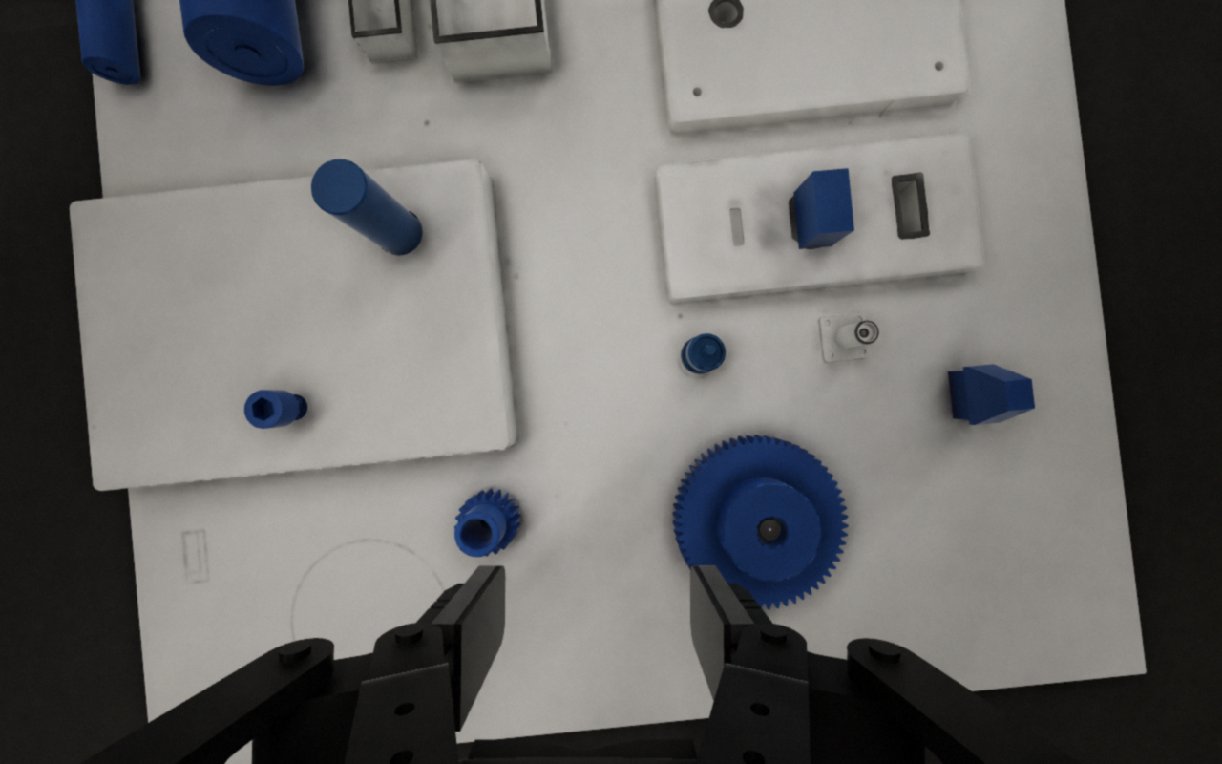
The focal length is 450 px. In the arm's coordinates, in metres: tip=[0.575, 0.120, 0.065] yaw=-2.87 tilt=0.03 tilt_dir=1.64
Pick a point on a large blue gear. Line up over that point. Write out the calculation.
Large blue gear: pixel (719, 529)
Spot straight below the gripper: (601, 547)
Offset right in the image ≈ 0.042 m
Offset up in the image ≈ 0.012 m
Image right, in the arm's axes = (cos(yaw), sin(yaw)) = (cos(-2.87), sin(-2.87)) = (-0.963, -0.268)
Image up, in the arm's axes = (-sin(yaw), cos(yaw)) = (0.268, -0.963)
Move = offset right * image right + offset up * image up = 0.042 * (-0.963, -0.268) + 0.012 * (0.268, -0.963) = (-0.037, -0.023) m
Goal = tip + move = (0.575, 0.120) + (-0.037, -0.023) = (0.538, 0.097) m
Length of the move = sqrt((-0.037)^2 + (-0.023)^2) = 0.044 m
Lined up already (within 0.02 m)? 0.044 >= 0.02, so no
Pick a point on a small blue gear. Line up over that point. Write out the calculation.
Small blue gear: pixel (490, 501)
Spot straight below the gripper: (601, 547)
Offset right in the image ≈ -0.041 m
Offset up in the image ≈ 0.021 m
Image right, in the arm's axes = (cos(yaw), sin(yaw)) = (cos(-2.87), sin(-2.87)) = (-0.963, -0.268)
Image up, in the arm's axes = (-sin(yaw), cos(yaw)) = (0.268, -0.963)
Move = offset right * image right + offset up * image up = -0.041 * (-0.963, -0.268) + 0.021 * (0.268, -0.963) = (0.045, -0.009) m
Goal = tip + move = (0.575, 0.120) + (0.045, -0.009) = (0.620, 0.111) m
Length of the move = sqrt(0.045^2 + (-0.009)^2) = 0.046 m
Lined up already (within 0.02 m)? 0.046 >= 0.02, so no
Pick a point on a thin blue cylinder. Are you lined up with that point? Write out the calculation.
Thin blue cylinder: pixel (114, 48)
Spot straight below the gripper: (601, 547)
Offset right in the image ≈ -0.180 m
Offset up in the image ≈ 0.187 m
Image right, in the arm's axes = (cos(yaw), sin(yaw)) = (cos(-2.87), sin(-2.87)) = (-0.963, -0.268)
Image up, in the arm's axes = (-sin(yaw), cos(yaw)) = (0.268, -0.963)
Move = offset right * image right + offset up * image up = -0.180 * (-0.963, -0.268) + 0.187 * (0.268, -0.963) = (0.223, -0.132) m
Goal = tip + move = (0.575, 0.120) + (0.223, -0.132) = (0.798, -0.012) m
Length of the move = sqrt(0.223^2 + (-0.132)^2) = 0.259 m
Lined up (within 0.02 m)? 0.259 >= 0.02, so no
